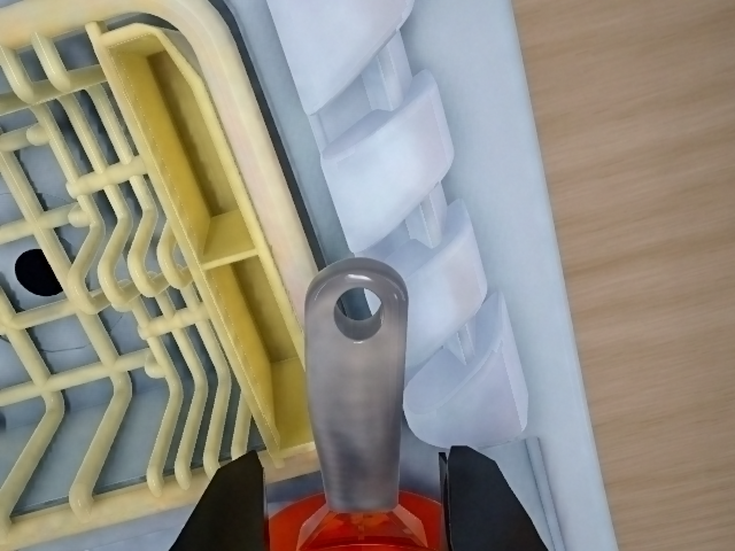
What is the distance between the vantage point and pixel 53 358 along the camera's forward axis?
0.24m

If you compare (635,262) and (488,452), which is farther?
(635,262)

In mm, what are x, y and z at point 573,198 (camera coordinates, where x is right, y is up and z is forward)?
(76, 28, 254)

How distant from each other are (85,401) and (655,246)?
0.22m

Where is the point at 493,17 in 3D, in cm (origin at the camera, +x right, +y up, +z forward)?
(2.7, 5.6, 14.9)

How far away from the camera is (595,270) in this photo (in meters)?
0.27

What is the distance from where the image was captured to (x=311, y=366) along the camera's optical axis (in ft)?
0.46

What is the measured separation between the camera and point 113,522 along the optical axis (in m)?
0.20

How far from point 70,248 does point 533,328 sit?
0.489ft

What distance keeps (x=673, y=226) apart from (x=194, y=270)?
18.3cm

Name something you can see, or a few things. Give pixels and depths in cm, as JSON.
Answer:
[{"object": "yellow dish rack", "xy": [165, 78], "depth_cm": 18.6}]

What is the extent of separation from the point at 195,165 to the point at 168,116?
0.02 m

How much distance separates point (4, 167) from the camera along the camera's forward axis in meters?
0.21

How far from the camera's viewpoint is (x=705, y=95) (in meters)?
0.24

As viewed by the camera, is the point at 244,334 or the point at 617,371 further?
the point at 617,371

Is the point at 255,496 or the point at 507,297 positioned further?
the point at 507,297

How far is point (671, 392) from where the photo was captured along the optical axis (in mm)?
289

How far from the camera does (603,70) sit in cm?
23.6
